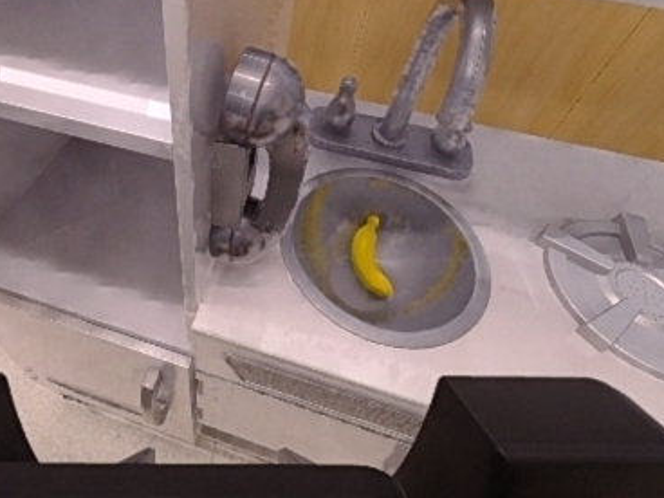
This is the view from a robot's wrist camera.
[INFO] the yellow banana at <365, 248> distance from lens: 16 inches
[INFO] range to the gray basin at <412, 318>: 15 inches
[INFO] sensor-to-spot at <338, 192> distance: 16 inches
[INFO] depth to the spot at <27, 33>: 7 inches
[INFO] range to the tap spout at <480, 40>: 10 inches
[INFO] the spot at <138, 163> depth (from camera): 17 inches
